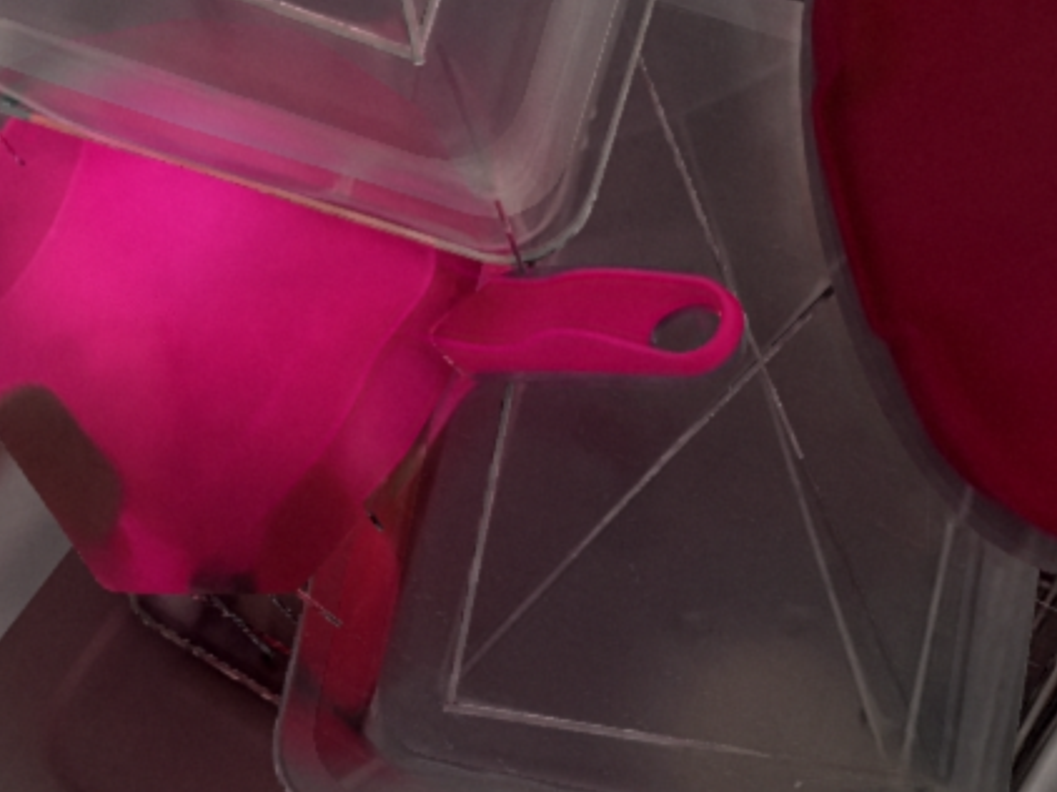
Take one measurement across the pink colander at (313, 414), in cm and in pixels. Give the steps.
Real size ~ 10.7 cm
Edges: (272, 593), (358, 223)
Size in the image = sqrt((358 - 272)**2 + (593 - 223)**2) = 380 px
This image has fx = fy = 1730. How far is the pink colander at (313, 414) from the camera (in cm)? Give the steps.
Distance from the camera = focal length * real size / size in the image = 1730 * 10.7 / 380 = 48.7 cm
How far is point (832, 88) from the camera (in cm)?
49.3
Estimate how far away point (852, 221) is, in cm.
48.0
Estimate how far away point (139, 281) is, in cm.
45.1
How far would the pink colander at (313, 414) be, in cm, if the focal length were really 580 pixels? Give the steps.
Distance from the camera = focal length * real size / size in the image = 580 * 10.7 / 380 = 16.3 cm
